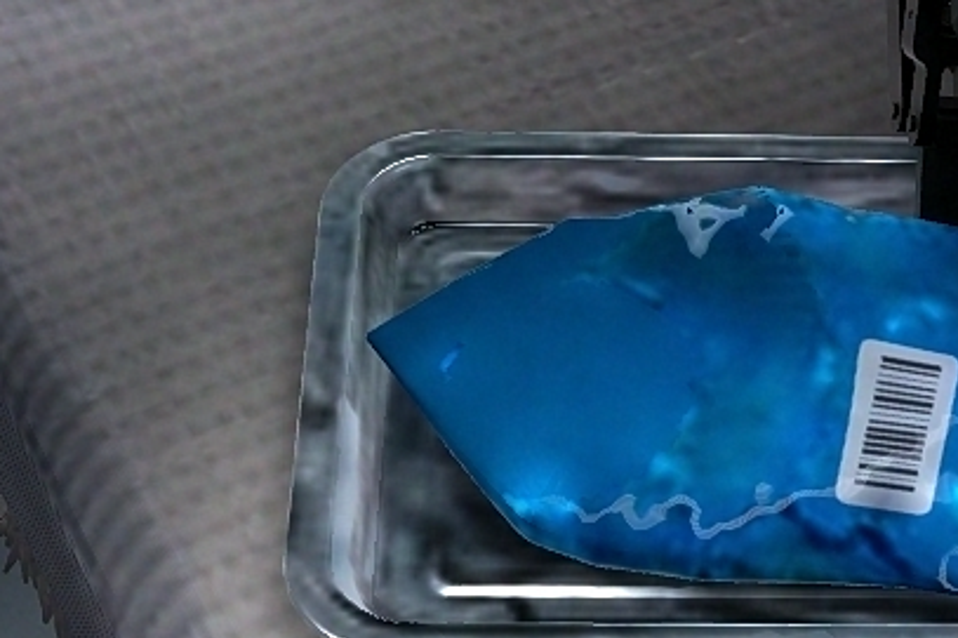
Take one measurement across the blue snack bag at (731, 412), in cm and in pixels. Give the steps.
Actual size: about 10.4 cm
Endpoints: (712, 581), (757, 188)
Apparent size = sqrt((757 - 712)^2 + (581 - 188)^2) = 396 px
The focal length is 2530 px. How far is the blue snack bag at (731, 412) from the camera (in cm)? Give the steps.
Depth = focal length * actual size / apparent size = 2530 * 10.4 / 396 = 66.4 cm
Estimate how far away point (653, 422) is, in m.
0.652
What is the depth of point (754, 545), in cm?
63.5
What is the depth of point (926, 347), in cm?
66.4
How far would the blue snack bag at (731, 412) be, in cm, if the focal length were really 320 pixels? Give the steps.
Depth = focal length * actual size / apparent size = 320 * 10.4 / 396 = 8.4 cm
